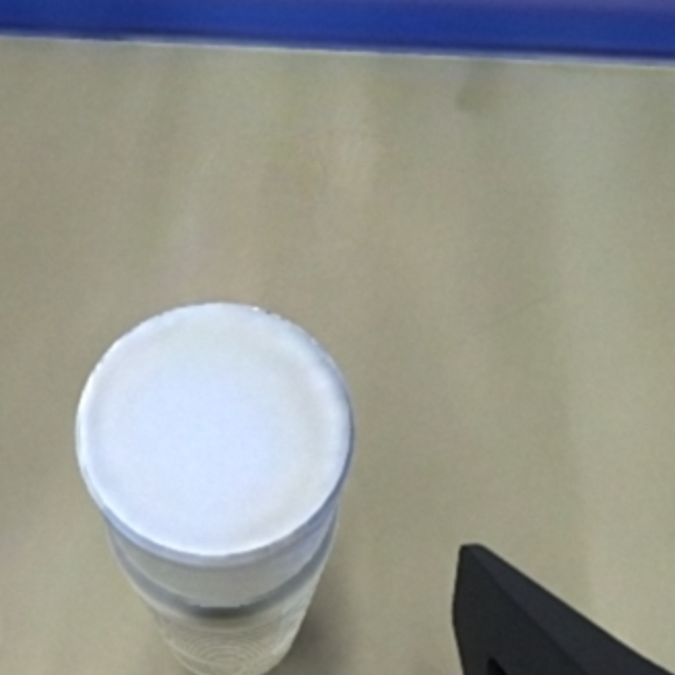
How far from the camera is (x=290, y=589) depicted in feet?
0.388

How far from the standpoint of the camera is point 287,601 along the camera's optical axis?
0.121 meters

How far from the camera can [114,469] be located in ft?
0.306

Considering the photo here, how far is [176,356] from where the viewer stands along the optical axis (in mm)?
102

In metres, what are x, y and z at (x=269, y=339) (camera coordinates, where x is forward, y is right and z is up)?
(0.104, -0.010, -0.001)

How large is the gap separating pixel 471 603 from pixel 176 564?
0.039 metres

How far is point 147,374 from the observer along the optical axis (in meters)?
0.100

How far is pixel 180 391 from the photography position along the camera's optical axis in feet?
0.326

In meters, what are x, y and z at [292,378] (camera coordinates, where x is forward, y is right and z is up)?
(0.102, -0.007, -0.006)

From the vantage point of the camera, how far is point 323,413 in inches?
3.94

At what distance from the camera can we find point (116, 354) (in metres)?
0.101

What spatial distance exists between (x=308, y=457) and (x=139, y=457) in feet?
0.069

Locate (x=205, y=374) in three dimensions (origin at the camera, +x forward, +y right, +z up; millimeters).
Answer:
(101, -18, -5)

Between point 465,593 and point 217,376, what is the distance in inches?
1.74

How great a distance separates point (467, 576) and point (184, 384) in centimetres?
4.5

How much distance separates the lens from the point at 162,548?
0.294ft
